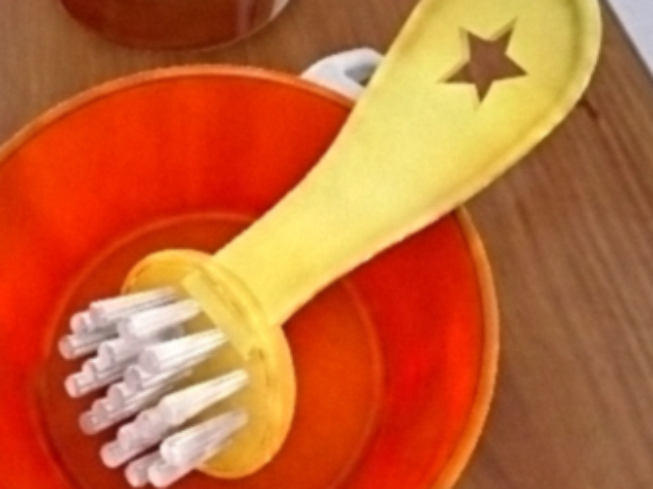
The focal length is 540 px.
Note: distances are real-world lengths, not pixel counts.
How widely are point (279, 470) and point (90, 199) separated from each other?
0.067 meters

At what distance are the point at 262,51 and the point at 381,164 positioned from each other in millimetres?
85

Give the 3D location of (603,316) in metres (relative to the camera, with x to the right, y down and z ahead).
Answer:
(0.063, 0.018, 0.138)

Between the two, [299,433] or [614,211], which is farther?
[614,211]

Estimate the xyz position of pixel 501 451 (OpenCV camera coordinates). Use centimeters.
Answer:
(3.6, 4.4, 11.8)

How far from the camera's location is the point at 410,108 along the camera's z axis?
0.092m

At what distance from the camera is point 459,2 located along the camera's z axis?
0.088 meters

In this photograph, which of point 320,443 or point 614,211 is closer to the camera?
point 320,443

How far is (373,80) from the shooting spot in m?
0.093

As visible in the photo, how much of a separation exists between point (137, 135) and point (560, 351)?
10.4 centimetres

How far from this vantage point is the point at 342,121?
0.101m

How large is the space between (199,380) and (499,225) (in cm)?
9.0

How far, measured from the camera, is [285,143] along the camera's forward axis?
0.361 feet

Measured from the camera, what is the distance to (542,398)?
125 millimetres

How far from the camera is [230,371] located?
0.275ft

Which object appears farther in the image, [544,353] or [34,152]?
[544,353]

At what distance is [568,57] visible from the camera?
0.082 metres

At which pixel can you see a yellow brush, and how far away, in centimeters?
(236,363), 8.3 centimeters
